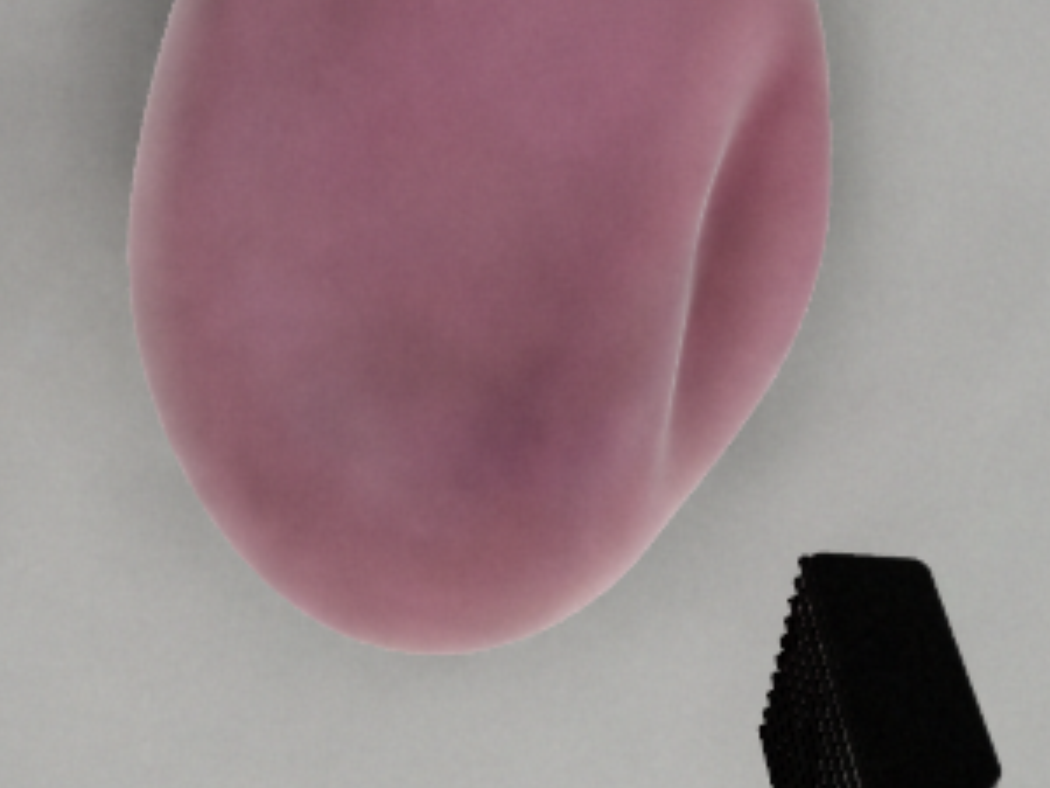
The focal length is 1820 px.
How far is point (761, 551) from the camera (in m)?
0.189
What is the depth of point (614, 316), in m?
0.134
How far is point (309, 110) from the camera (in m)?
0.130
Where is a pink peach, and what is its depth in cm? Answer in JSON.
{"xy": [484, 306], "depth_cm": 13.0}
